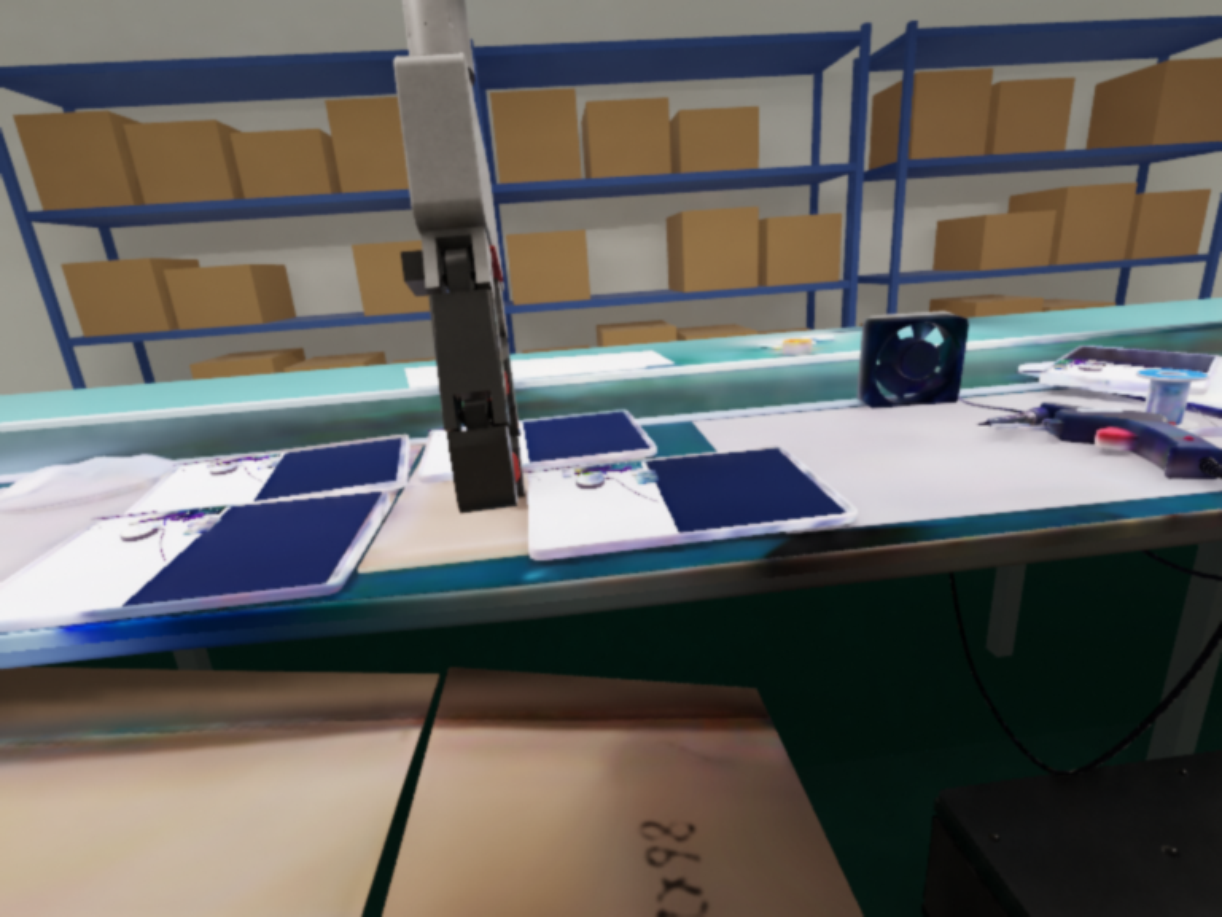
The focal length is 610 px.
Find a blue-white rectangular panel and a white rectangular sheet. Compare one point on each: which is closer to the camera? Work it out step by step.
Blue-white rectangular panel: at (748, 481), depth ≈ 52.8 cm
White rectangular sheet: at (575, 363), depth ≈ 129.9 cm
Comparison: 52.8 < 129.9
Closer to the camera: blue-white rectangular panel
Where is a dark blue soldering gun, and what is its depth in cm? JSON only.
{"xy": [1190, 449], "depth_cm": 49.7}
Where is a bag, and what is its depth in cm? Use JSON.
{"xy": [27, 500], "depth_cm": 61.6}
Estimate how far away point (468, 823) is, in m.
0.341
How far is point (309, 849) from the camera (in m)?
0.321
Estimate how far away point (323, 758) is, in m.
0.383
